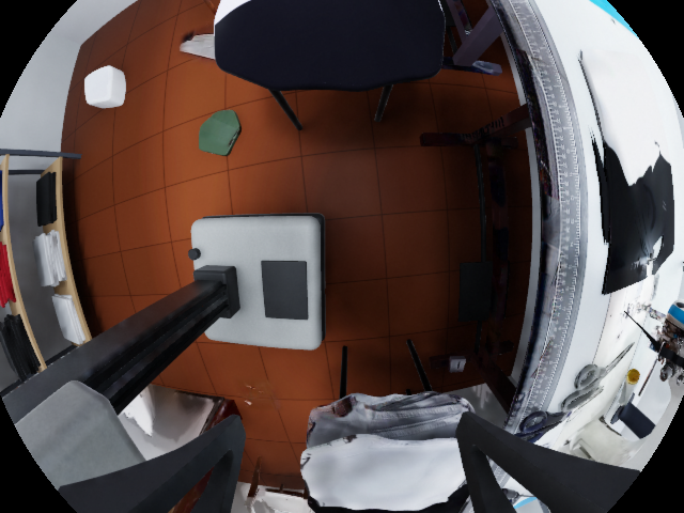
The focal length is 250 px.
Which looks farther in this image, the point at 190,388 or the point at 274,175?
the point at 190,388

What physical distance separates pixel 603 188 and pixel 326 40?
18.25 inches

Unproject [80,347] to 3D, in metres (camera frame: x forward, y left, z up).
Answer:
(0.261, 0.470, -0.164)

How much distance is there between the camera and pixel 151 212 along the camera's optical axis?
96.5 centimetres

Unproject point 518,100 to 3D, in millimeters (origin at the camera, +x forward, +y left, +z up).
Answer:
(809, -809, 711)

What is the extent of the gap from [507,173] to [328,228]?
79.5 cm

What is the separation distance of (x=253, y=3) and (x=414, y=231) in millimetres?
882

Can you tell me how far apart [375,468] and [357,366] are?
0.635m

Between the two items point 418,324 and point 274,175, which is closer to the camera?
point 274,175

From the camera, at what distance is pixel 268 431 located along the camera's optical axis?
1191mm

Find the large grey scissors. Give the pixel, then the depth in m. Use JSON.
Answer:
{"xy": [591, 383], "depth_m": 0.217}

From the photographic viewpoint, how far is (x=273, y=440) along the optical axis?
120.9 centimetres

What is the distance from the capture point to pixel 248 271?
798mm

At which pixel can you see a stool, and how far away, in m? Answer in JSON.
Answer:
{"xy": [415, 357], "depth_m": 0.895}

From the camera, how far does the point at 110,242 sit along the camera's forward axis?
1003 millimetres

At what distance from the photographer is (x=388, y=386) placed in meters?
1.091

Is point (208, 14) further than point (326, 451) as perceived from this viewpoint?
Yes

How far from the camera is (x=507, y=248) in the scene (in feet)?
2.546

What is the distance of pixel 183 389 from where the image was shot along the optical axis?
45.84 inches
